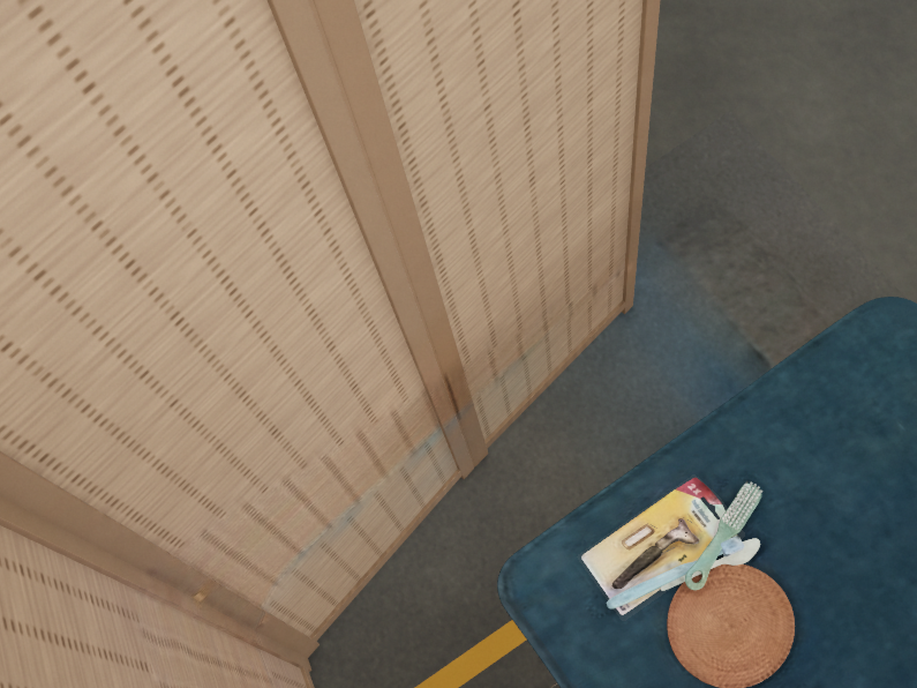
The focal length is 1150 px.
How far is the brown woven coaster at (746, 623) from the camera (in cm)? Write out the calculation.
True size ≈ 16.0 cm
Edges: (674, 655), (788, 600)
Apparent size = √((788 - 674)² + (655 - 600)²) = 127 px
Depth = focal length · true size / apparent size = 1150 · 16.0 / 127 = 144.9 cm
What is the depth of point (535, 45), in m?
1.348
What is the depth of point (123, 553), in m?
1.357
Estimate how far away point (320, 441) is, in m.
1.625
